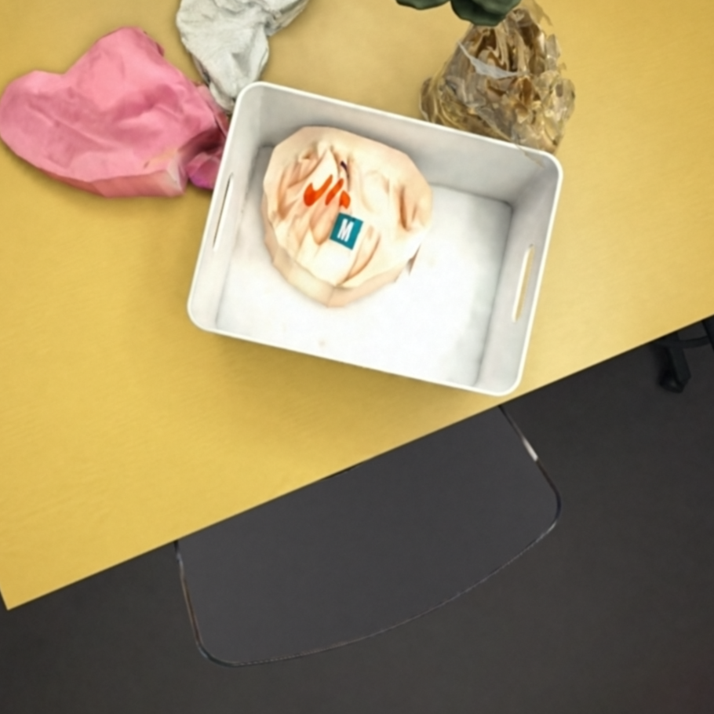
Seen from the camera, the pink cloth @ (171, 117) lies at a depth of 37.3 inches.
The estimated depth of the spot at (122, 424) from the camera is 38.1 inches.
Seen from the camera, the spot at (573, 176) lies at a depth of 40.8 inches.
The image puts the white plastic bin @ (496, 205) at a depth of 40.2 inches.
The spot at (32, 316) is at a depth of 38.1 inches.
